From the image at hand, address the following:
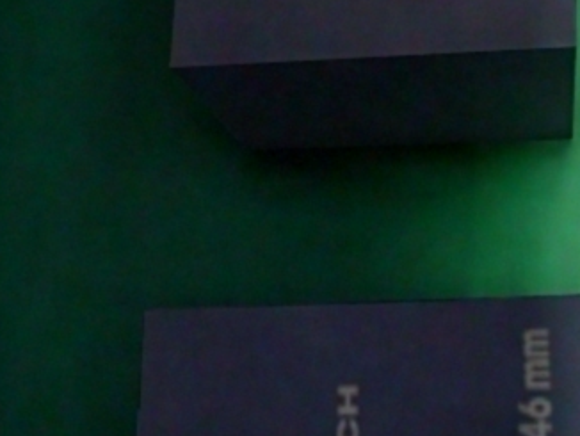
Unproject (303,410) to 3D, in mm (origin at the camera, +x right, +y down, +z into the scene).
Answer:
(3, 38, 195)

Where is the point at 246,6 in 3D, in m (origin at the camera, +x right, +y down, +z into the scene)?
(-0.010, -0.048, 0.225)

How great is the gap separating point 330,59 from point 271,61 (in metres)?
0.013

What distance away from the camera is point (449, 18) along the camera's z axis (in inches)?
8.32

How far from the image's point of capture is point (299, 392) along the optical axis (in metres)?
0.196

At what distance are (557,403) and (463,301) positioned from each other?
0.027 m

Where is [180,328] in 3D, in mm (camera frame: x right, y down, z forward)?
(-23, 23, 206)

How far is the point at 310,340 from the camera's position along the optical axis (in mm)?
198

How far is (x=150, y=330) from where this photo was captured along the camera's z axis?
0.208 metres

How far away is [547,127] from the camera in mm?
248

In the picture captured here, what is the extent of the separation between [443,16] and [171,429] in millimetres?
104

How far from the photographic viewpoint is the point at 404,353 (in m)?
0.192

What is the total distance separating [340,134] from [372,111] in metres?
0.020

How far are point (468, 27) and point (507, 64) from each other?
0.012 m

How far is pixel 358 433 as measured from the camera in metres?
0.191

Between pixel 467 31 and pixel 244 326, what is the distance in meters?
0.078

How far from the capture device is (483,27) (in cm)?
20.9

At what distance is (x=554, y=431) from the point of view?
181 mm
